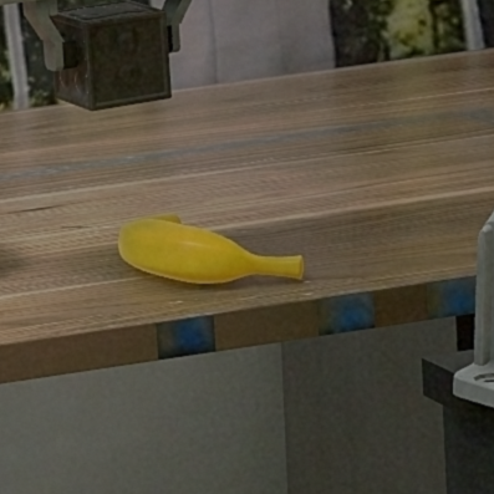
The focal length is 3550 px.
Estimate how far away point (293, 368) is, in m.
3.730
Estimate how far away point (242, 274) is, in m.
2.142
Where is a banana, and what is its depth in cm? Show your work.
Position in the image: (154, 235)
Edge pixels: (203, 283), (215, 234)
Size in pixels = sqrt((215 - 203)^2 + (283 - 234)^2) = 50 px
True size: about 3.1 cm
Depth = focal length * true size / size in pixels = 3550 * 3.1 / 50 = 220.1 cm
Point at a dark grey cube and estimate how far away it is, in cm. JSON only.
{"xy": [142, 75], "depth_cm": 215.7}
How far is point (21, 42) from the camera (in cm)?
281.0
